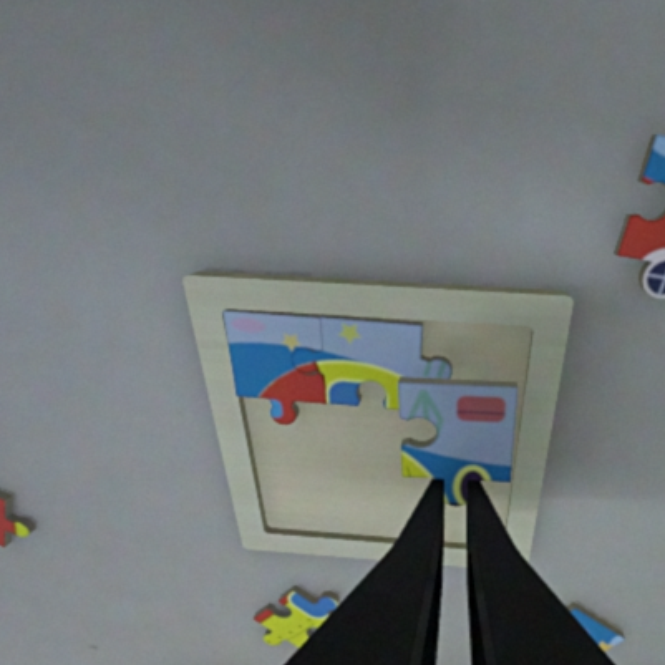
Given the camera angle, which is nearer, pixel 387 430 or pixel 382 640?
pixel 382 640

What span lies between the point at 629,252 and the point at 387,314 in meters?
0.066

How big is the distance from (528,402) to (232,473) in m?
0.103

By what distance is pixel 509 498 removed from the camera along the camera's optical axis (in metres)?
0.117

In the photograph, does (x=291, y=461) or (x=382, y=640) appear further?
(x=291, y=461)

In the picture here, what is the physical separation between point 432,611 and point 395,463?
4.9 centimetres

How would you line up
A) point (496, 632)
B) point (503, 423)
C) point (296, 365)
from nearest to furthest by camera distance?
point (496, 632) < point (503, 423) < point (296, 365)

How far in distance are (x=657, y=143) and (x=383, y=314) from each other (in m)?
0.079

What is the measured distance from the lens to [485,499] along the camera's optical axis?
0.082 metres

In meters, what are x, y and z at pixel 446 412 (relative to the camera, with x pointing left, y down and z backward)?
(-0.028, 0.020, -0.088)

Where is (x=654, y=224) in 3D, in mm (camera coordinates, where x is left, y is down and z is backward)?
(-78, -26, -74)

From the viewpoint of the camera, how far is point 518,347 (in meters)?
0.098

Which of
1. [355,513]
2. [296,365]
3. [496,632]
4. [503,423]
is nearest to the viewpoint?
[496,632]

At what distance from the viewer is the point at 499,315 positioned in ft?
0.309

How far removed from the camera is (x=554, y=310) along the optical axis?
88 millimetres

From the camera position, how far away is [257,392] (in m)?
0.129

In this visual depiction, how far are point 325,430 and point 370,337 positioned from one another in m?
0.039

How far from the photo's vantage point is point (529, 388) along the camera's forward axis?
0.324 feet

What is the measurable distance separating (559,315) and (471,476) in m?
0.048

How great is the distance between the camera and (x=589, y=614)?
12.9cm

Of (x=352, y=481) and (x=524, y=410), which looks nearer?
(x=524, y=410)

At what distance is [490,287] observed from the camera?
0.315 feet

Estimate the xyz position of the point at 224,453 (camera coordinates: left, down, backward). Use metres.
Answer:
(0.032, 0.041, -0.144)
